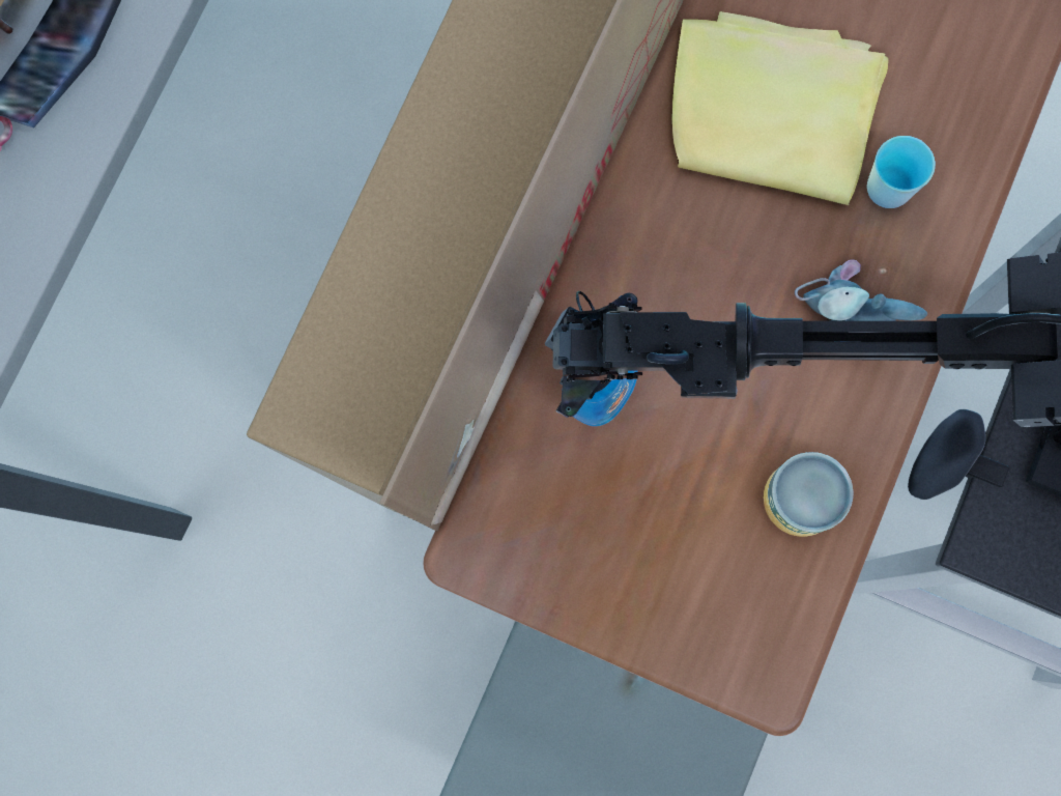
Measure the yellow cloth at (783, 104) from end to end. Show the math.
Physical span ≈ 18.2 cm
Edge pixels: (674, 80), (871, 124)
Span in the image = √((871 - 674)² + (124 - 80)²) = 202 px
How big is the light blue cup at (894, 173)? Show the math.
Physical span ≈ 7.0 cm
Edge pixels: (870, 198), (925, 143)
Span in the image = √((925 - 870)² + (198 - 143)²) = 78 px
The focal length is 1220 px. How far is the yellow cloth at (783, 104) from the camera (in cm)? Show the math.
Distance from the camera = focal length · physical span / span in the image = 1220 · 18.2 / 202 = 109.9 cm
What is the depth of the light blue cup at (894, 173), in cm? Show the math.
Distance from the camera = focal length · physical span / span in the image = 1220 · 7.0 / 78 = 109.5 cm
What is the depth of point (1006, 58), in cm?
111.5
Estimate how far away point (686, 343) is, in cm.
75.4
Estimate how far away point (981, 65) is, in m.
1.11
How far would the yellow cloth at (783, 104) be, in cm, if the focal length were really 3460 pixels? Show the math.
Distance from the camera = focal length · physical span / span in the image = 3460 · 18.2 / 202 = 311.7 cm
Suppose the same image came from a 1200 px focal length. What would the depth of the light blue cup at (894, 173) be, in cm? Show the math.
Distance from the camera = focal length · physical span / span in the image = 1200 · 7.0 / 78 = 107.7 cm
